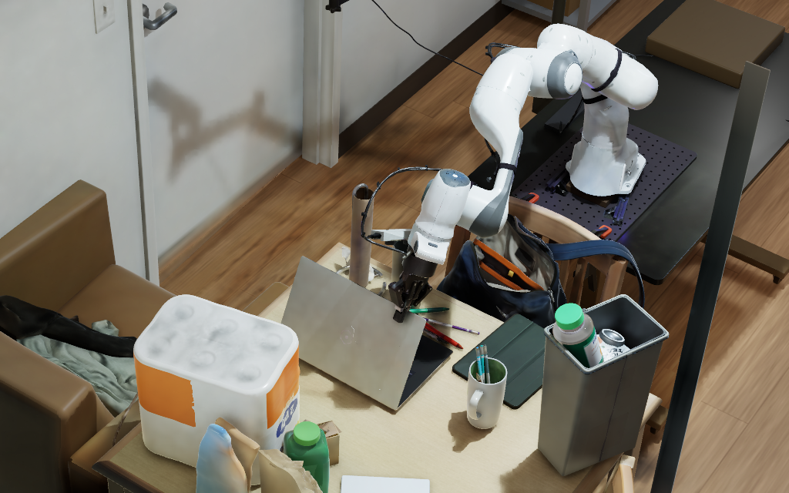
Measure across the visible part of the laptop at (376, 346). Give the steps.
Real span ≈ 37.1 cm
Edges: (288, 298), (430, 375)
Span in pixels = √((430 - 288)² + (375 - 298)²) = 162 px
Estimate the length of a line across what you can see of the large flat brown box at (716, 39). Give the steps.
Real span ≈ 30.9 cm
Edges: (665, 19), (765, 59)
Span in pixels = √((765 - 665)² + (59 - 19)²) = 108 px
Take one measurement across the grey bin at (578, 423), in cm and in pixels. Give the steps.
Real span ≈ 23.3 cm
Edges: (542, 382), (650, 388)
Span in pixels = √((650 - 542)² + (388 - 382)²) = 108 px
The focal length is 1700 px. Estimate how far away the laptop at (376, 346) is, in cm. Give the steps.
Depth = focal length · real span / span in pixels = 1700 · 37.1 / 162 = 389.3 cm
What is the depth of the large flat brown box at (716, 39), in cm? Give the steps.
Depth = focal length · real span / span in pixels = 1700 · 30.9 / 108 = 486.4 cm
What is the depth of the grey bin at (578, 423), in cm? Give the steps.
Depth = focal length · real span / span in pixels = 1700 · 23.3 / 108 = 366.8 cm
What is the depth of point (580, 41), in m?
3.940
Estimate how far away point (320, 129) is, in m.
5.619
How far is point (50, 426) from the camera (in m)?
3.726
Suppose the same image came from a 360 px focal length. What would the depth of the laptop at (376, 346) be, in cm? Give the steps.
Depth = focal length · real span / span in pixels = 360 · 37.1 / 162 = 82.4 cm
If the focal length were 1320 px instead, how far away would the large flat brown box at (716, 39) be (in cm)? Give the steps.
Depth = focal length · real span / span in pixels = 1320 · 30.9 / 108 = 377.7 cm
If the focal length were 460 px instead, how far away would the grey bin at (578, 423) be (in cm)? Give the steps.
Depth = focal length · real span / span in pixels = 460 · 23.3 / 108 = 99.2 cm
